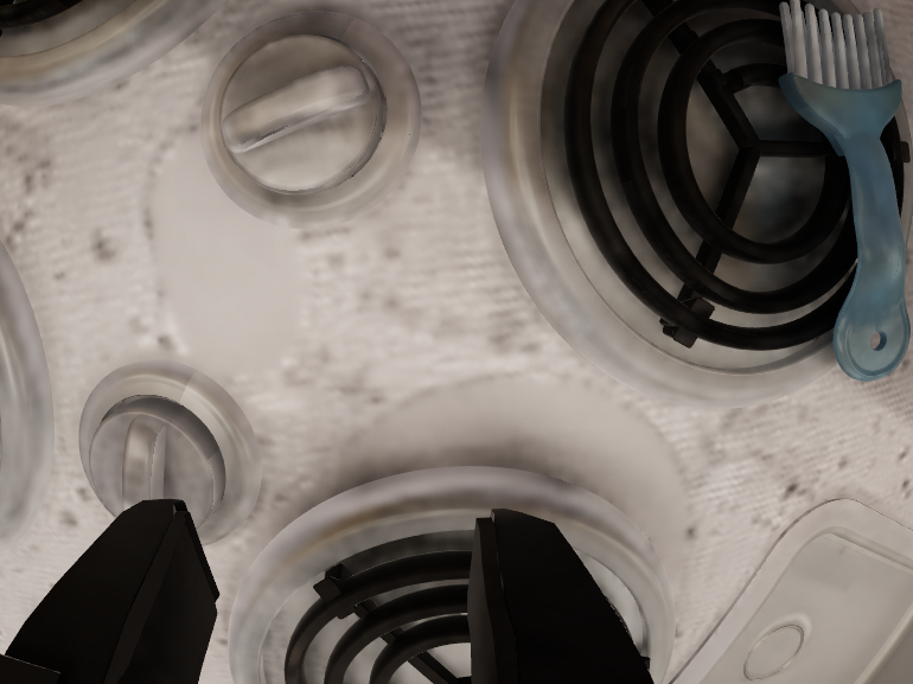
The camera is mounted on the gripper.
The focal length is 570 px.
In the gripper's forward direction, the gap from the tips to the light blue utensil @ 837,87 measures 54 mm.
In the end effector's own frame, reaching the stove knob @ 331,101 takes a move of 5 mm left, 62 mm up and 58 mm forward.
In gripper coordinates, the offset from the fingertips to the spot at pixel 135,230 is 58 mm left, 32 mm up and 69 mm forward.
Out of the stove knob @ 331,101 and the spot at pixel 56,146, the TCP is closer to the stove knob @ 331,101.
